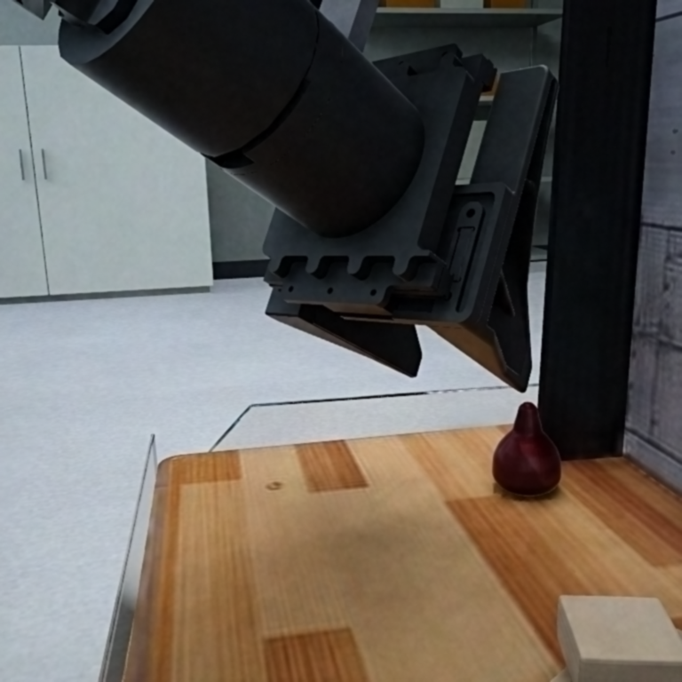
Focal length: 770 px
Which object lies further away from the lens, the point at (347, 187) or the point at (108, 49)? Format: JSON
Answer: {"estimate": "point at (347, 187)"}
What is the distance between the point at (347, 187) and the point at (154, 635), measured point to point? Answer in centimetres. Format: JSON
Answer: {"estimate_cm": 16}
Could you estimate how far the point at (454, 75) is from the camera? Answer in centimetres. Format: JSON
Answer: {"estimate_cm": 26}
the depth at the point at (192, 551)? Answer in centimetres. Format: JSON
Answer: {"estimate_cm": 31}
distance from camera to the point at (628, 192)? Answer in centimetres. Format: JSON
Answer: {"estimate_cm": 36}
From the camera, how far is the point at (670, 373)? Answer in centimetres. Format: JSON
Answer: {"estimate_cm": 35}
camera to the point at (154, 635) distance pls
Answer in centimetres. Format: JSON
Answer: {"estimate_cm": 26}
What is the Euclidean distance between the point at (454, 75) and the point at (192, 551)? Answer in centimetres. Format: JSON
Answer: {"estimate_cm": 21}
